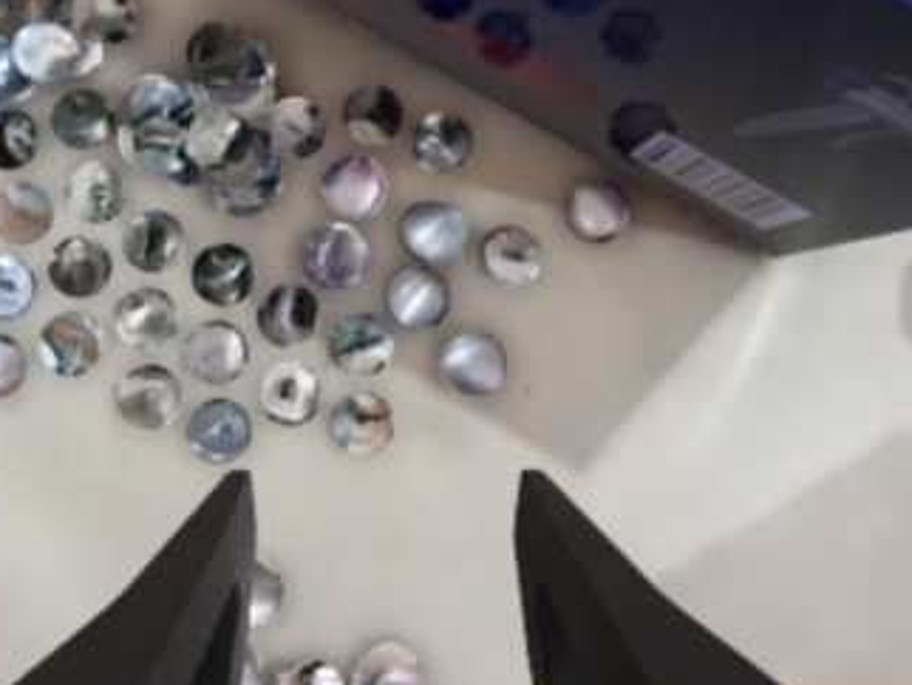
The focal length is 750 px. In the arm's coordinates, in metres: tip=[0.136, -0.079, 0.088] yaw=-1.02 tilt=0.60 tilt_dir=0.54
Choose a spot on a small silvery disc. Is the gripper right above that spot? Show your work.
Small silvery disc: at (468, 375)
Going straight down, the gripper lands at: (373, 414)
Gap right in the picture ~ 0.030 m
Gap up in the picture ~ 0.012 m
Picture right, in the arm's axes = (cos(yaw), sin(yaw)) = (cos(-1.02), sin(-1.02)) = (0.523, -0.852)
Picture up, in the arm's axes = (-sin(yaw), cos(yaw)) = (0.852, 0.523)
Move = gap right * picture right + gap up * picture up = 0.030 * (0.523, -0.852) + 0.012 * (0.852, 0.523) = (0.026, -0.019) m
Target = tip + move = (0.136, -0.079) + (0.026, -0.019) = (0.162, -0.098) m
Distance to move = sqrt(0.026**2 + (-0.019)**2) = 0.032 m
Lined up (within 0.02 m)? 0.032 >= 0.02, so no
